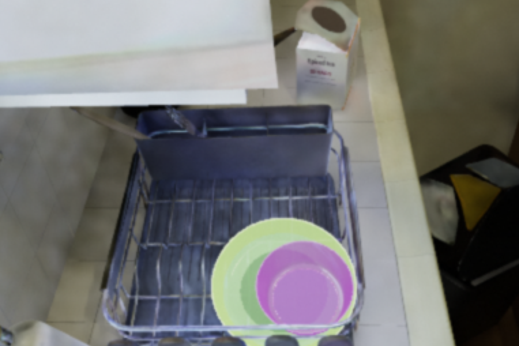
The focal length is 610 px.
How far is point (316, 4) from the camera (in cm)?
116.7
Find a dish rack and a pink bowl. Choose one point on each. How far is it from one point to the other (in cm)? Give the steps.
Dish rack: at (170, 262), depth ≈ 91.8 cm
Pink bowl: at (297, 294), depth ≈ 79.2 cm
Difference in the image plane ≈ 18.2 cm
Depth difference = 91.8 - 79.2 = 12.6 cm
Straight-line distance = sqrt(difference in the image plane^2 + depth difference^2) = sqrt(18.2^2 + 12.6^2) = 22.1 cm
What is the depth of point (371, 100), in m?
1.190
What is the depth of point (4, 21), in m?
0.432
